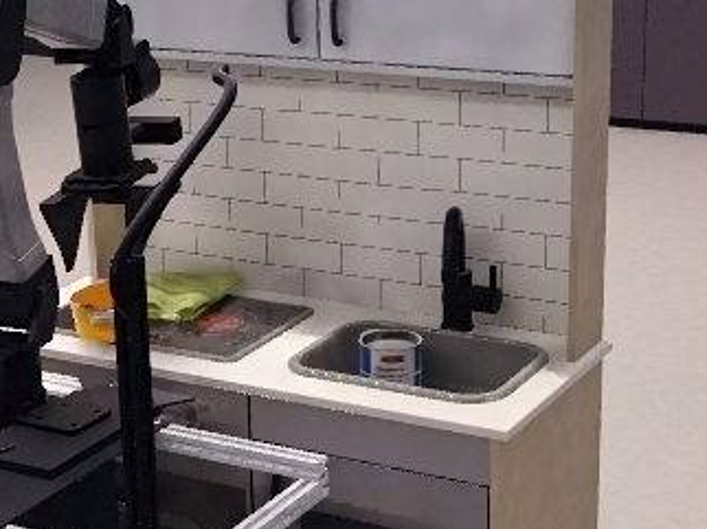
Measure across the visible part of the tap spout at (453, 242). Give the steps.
Actual size ≈ 8.4 cm
Opposite edges: (453, 206), (453, 283)
Size in pixels = 283 - 206 = 77 px
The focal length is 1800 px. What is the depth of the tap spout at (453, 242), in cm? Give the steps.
Depth = focal length × actual size / size in pixels = 1800 × 8.4 / 77 = 196.4 cm
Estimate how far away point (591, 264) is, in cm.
186.3
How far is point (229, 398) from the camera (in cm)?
187.9
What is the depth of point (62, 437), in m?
1.719
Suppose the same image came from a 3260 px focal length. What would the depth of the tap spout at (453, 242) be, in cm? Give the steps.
Depth = focal length × actual size / size in pixels = 3260 × 8.4 / 77 = 355.6 cm
